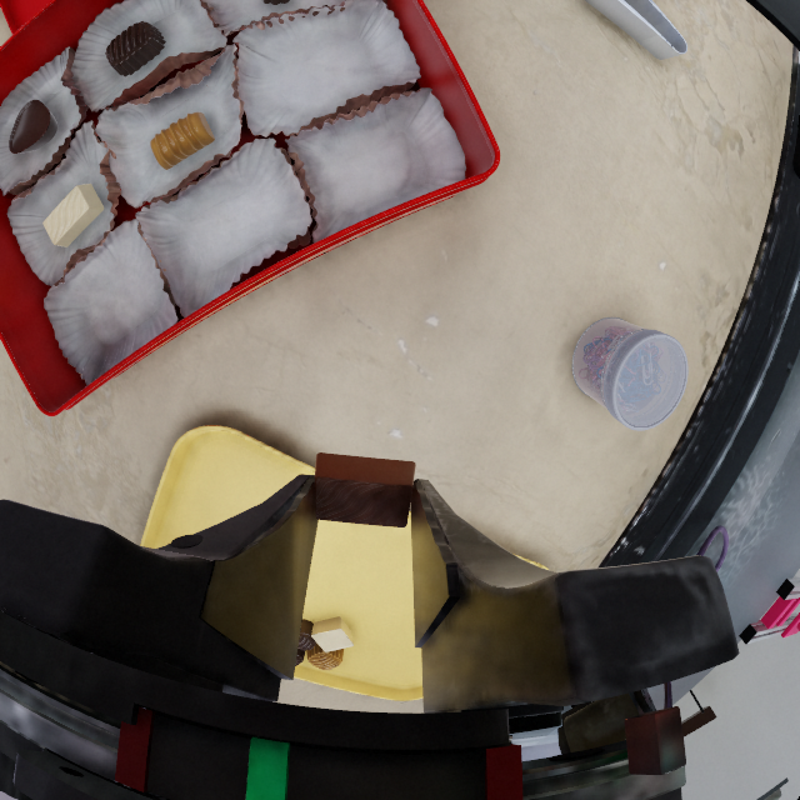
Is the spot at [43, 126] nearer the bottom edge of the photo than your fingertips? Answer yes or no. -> no
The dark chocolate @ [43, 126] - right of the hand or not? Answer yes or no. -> no
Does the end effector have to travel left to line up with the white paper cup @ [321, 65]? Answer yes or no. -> yes
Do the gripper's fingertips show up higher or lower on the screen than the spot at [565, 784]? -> higher
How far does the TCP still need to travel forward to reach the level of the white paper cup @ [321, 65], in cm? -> 16.1 centimeters
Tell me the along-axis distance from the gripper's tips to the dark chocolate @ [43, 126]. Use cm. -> 12.3 centimeters
